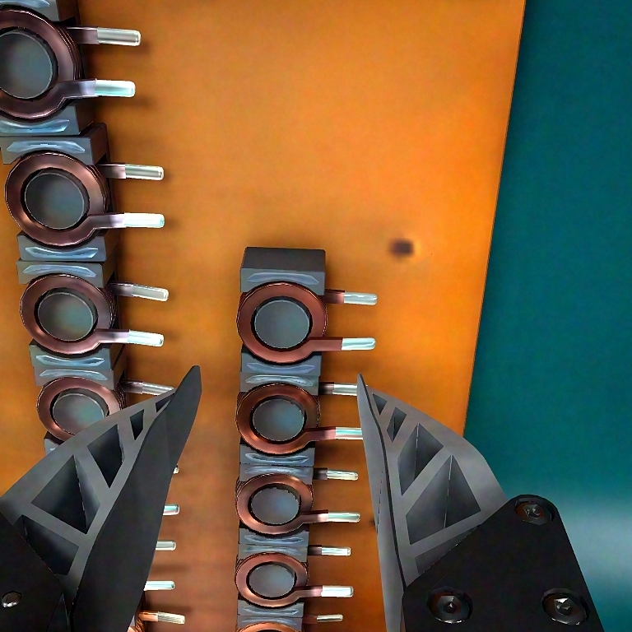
pixel column 86, row 123 alignment move from the gripper's centerline:
left by 48 mm, up by 50 mm
fingers-to-pixel column 188, row 55 vertical offset, tool frame:
up by 65 mm
gripper translation to pixel column 245, row 532:
left by 13 mm, down by 79 mm, forward by 35 mm
fingertip advance needed to reach the copper coil core at column 76, row 337:
35 mm
pixel column 188, row 55 approach depth from the gripper tips:
50 mm
